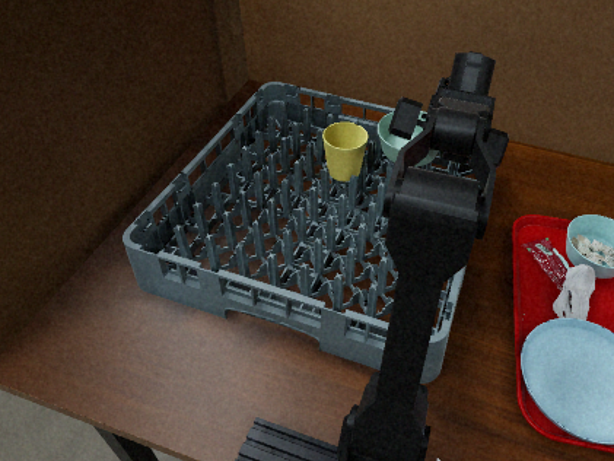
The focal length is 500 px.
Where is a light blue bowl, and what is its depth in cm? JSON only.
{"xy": [608, 237], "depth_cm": 90.7}
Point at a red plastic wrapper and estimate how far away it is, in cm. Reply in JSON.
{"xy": [544, 256], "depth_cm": 87.0}
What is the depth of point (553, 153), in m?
1.111
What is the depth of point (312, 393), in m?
0.690
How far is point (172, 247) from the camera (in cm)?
83.4
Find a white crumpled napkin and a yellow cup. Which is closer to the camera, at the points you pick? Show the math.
White crumpled napkin: at (579, 293), depth ≈ 79.3 cm
Yellow cup: at (340, 139), depth ≈ 89.9 cm
Compare the depths: 79.3 < 89.9
Closer to the camera: white crumpled napkin
